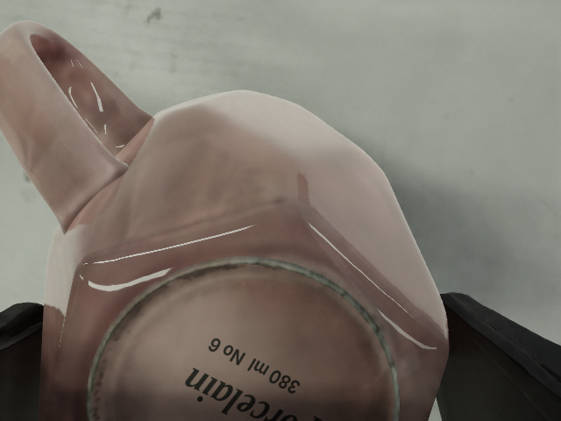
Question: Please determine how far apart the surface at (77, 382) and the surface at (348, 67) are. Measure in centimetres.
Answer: 18.3 cm.

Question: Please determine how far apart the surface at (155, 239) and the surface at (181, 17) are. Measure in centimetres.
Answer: 17.0 cm.

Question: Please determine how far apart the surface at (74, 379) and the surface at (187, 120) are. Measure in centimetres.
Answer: 5.5 cm.

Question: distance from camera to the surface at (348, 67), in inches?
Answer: 10.0 in.

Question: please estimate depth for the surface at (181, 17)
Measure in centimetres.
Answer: 24.8 cm.

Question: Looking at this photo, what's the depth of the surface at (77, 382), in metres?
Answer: 0.099 m.

